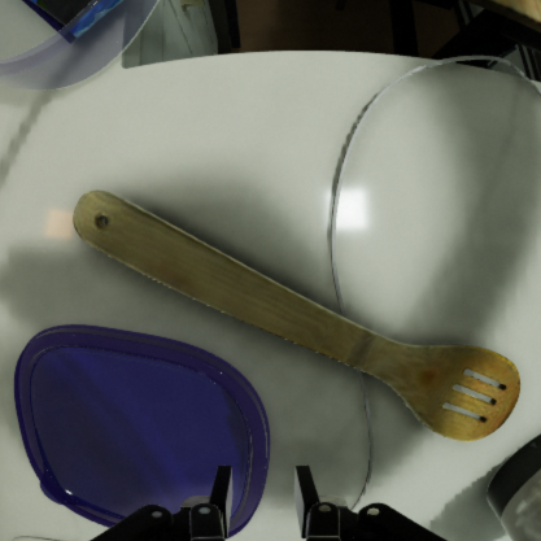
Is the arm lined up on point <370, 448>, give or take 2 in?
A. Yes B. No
B
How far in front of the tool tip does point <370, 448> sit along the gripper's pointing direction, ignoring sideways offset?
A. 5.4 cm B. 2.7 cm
B
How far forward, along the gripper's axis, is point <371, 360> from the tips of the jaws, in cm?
0.8 cm
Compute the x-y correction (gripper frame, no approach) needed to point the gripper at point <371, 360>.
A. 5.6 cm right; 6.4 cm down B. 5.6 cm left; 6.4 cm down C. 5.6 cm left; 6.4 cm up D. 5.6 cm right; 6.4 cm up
D
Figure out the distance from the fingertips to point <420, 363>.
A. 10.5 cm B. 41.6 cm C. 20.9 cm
A
